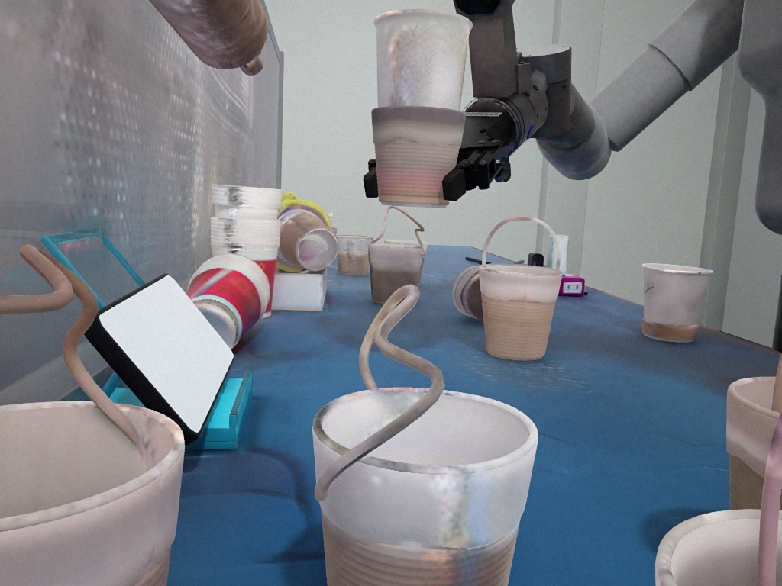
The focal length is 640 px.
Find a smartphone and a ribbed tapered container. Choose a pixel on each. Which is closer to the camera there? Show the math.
Smartphone: at (147, 357), depth ~ 30.1 cm
Ribbed tapered container: at (405, 140), depth ~ 43.8 cm
Comparison: 30.1 < 43.8
Answer: smartphone
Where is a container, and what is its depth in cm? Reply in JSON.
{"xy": [414, 490], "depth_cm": 16.3}
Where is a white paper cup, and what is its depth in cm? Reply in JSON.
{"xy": [667, 321], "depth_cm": 66.1}
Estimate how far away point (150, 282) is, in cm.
37.9
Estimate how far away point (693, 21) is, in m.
0.851
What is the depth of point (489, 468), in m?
0.165
